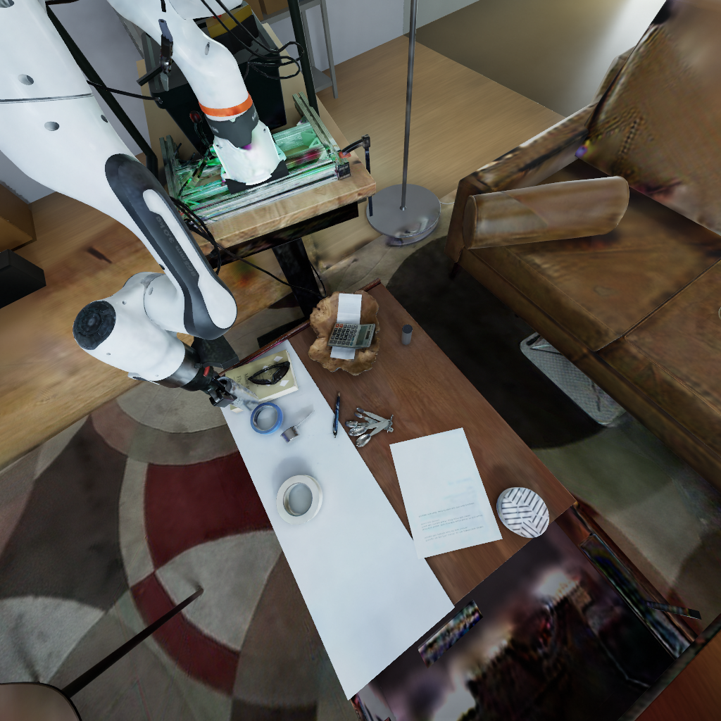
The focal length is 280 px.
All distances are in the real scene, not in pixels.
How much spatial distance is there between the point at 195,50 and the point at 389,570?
1192 mm

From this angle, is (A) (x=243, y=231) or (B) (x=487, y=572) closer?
(B) (x=487, y=572)

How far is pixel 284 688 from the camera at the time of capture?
35.64 inches

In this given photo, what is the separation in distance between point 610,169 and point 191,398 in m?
2.03

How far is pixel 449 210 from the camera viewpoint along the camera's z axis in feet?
5.51

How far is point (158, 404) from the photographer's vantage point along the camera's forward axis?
1.34 metres

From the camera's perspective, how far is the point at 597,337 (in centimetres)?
92.8

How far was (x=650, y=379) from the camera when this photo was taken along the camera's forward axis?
2.810 ft

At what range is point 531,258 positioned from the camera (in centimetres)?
100.6

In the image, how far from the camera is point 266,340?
4.278 feet

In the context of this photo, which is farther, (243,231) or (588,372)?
(588,372)

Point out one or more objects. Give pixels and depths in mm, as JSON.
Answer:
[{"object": "wooden dish", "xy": [326, 316], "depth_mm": 943}, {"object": "white paper slip", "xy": [352, 305], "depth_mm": 955}, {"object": "bolster cushion", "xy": [508, 217], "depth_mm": 896}, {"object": "long white board", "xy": [353, 529], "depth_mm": 714}, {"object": "white paper sheet", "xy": [452, 519], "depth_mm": 705}]

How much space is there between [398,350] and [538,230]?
612 millimetres

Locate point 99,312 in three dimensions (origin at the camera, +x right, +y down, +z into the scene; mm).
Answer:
(-364, -66, 384)

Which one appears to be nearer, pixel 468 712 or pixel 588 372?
pixel 468 712

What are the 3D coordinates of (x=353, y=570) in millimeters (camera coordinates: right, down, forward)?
(-16, 518, 679)

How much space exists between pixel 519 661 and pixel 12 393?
2.47 metres

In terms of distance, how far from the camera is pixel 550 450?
1.11 metres
